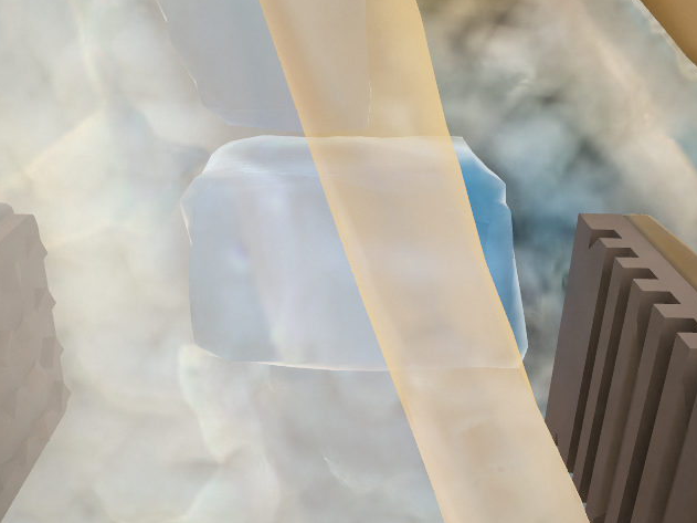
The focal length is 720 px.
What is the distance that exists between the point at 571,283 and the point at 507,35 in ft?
0.111

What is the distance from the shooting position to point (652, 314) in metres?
0.051

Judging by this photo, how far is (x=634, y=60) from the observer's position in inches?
3.45

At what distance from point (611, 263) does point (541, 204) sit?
0.030 m

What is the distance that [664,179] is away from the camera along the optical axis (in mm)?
89

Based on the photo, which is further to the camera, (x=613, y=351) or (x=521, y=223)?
(x=521, y=223)

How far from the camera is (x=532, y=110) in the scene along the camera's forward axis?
3.46 inches

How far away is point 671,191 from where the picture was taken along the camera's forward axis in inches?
3.53

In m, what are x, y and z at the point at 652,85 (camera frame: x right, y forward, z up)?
(0.037, 0.088, 0.022)

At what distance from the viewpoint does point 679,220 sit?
90 mm

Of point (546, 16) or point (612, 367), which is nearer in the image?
point (612, 367)

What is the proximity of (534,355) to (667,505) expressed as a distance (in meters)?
0.044

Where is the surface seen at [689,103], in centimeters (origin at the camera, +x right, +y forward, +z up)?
(4.3, 9.0, 2.0)

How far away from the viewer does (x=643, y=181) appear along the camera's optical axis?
8.9 centimetres

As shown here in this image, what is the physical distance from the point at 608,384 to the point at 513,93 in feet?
0.130

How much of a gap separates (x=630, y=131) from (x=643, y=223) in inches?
1.12

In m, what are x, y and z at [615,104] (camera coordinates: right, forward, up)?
(0.032, 0.087, 0.019)

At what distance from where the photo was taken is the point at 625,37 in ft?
0.290

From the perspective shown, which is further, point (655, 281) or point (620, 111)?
point (620, 111)

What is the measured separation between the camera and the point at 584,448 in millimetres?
64
